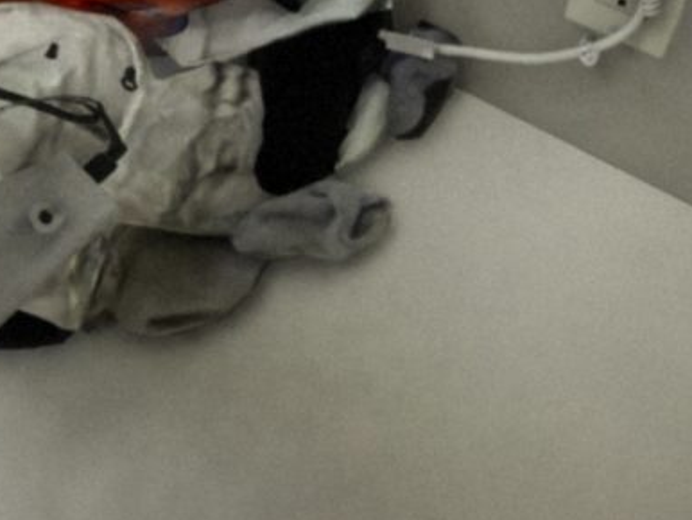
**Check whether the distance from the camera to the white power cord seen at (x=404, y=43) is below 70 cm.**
yes

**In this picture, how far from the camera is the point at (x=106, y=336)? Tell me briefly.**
52.1 cm.

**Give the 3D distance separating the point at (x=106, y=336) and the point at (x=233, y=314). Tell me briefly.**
Approximately 8.2 cm.

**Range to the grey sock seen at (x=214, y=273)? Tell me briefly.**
About 52.7 cm.

